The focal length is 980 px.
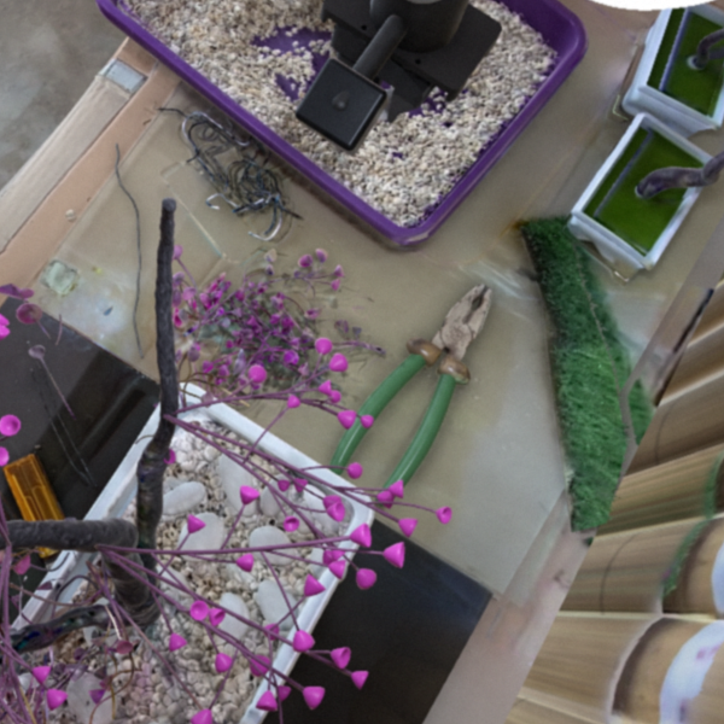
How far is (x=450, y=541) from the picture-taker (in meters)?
0.710

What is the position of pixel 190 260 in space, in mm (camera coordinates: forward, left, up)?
(739, 129, 77)

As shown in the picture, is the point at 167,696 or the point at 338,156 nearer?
the point at 167,696

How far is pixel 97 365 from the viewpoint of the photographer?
2.330 feet

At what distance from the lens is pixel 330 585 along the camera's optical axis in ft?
1.866

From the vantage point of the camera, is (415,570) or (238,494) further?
(415,570)

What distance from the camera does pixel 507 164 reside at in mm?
787

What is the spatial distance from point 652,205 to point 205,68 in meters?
0.355

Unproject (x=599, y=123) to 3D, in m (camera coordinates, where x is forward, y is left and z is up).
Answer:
(0.805, -0.194, 0.195)

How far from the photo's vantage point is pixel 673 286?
77.8cm

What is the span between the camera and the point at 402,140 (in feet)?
2.531

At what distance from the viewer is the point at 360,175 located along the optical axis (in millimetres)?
749

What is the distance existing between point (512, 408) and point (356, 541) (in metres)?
0.423

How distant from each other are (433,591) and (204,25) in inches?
18.16

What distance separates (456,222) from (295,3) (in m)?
0.218

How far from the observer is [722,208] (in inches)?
31.46

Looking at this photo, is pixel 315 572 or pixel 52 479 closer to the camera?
pixel 315 572
